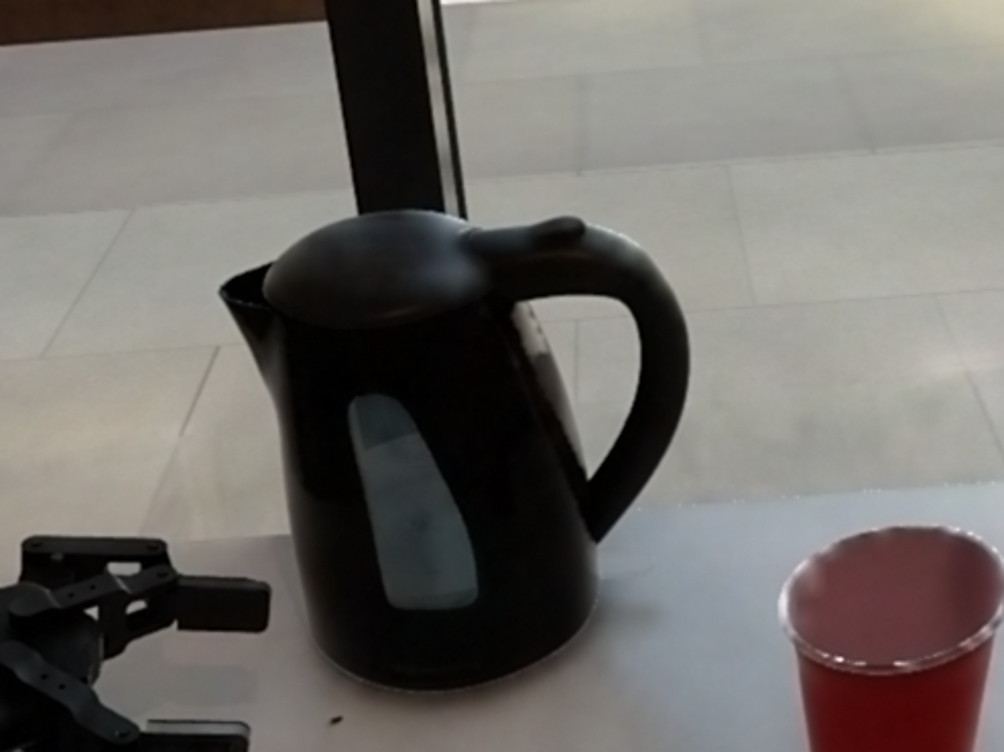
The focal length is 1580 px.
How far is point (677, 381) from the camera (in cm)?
78.7
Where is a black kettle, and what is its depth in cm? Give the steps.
Position in the image: (374, 427)
Endpoints: (426, 211), (546, 658)
Span in pixels = √((546 - 426)² + (658 - 211)²) = 463 px
True span ≈ 22.9 cm
Depth = focal length × true span / span in pixels = 1580 × 22.9 / 463 = 78.1 cm
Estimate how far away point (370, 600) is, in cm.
75.7
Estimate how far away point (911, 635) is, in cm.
69.9
